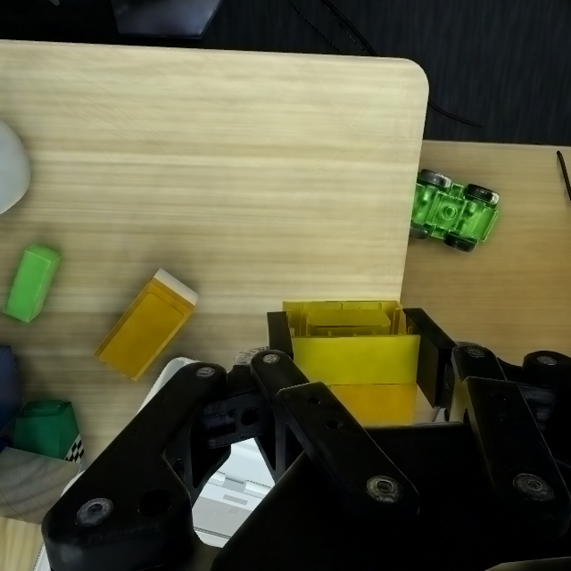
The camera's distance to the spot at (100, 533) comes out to 67 mm.
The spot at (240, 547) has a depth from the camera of 67 mm.
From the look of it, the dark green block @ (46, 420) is 301 mm from the camera.
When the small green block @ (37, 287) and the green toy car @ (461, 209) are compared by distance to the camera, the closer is the small green block.
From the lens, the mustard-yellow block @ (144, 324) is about 262 mm away.
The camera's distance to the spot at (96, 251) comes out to 278 mm.
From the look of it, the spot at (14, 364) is 303 mm from the camera.
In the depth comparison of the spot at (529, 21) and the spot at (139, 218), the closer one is the spot at (139, 218).
